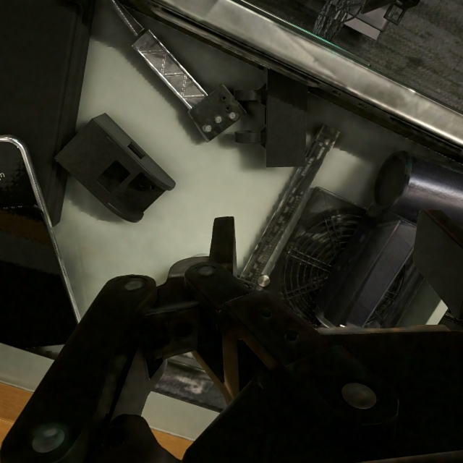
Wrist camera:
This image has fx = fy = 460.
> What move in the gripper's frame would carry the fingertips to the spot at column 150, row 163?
Left 10.0 centimeters; down 3.4 centimeters; forward 20.7 centimeters
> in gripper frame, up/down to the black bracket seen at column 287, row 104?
Up 1.3 centimeters
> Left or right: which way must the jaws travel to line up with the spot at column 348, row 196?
Right
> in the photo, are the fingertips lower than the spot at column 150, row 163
Yes
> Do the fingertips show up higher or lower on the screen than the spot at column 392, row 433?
Higher
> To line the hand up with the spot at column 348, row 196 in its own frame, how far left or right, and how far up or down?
Right 7.2 centimeters; down 7.2 centimeters
